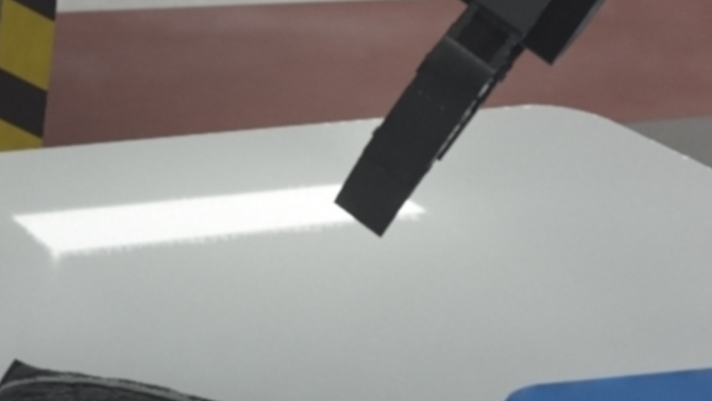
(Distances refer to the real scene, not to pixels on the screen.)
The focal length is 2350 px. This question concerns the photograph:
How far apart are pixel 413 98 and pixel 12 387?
10.05 inches

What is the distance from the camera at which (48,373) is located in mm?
1013

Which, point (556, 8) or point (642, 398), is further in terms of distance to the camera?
point (642, 398)

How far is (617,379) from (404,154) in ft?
0.54

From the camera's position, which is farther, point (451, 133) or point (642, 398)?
point (642, 398)

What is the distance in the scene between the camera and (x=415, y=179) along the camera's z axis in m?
0.85

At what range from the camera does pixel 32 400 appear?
983 millimetres

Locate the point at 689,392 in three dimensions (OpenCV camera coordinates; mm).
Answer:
(136, 78, 956)

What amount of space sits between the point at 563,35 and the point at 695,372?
18.8cm

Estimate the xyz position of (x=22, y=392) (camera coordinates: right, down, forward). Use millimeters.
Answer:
(-141, 82, 993)

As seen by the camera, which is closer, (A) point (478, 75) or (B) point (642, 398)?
(A) point (478, 75)

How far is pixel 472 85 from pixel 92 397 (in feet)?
0.80

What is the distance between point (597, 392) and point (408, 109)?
6.46 inches

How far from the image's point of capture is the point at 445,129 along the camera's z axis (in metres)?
0.85

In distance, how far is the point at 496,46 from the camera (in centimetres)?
87.4

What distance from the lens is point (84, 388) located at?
3.257 ft

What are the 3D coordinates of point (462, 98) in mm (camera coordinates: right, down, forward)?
(38, -36, 843)

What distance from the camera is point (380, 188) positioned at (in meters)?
0.87

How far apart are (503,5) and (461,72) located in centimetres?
3.1

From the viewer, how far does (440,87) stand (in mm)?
844

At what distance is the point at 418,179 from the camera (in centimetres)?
85.3
